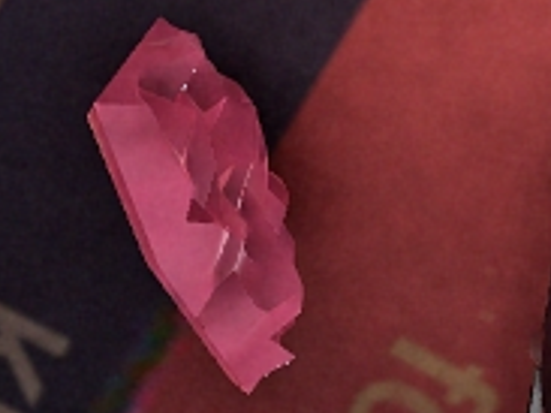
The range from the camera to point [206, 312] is 13.1 cm.
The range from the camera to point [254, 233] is 14.3 cm.
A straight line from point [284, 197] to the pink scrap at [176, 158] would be 4.1 cm long.
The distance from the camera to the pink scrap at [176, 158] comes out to 11.8 cm.
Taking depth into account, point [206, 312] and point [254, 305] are 0.7 cm apart.
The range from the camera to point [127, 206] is 11.9 cm.
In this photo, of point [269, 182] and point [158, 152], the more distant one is point [269, 182].
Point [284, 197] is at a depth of 15.6 cm.
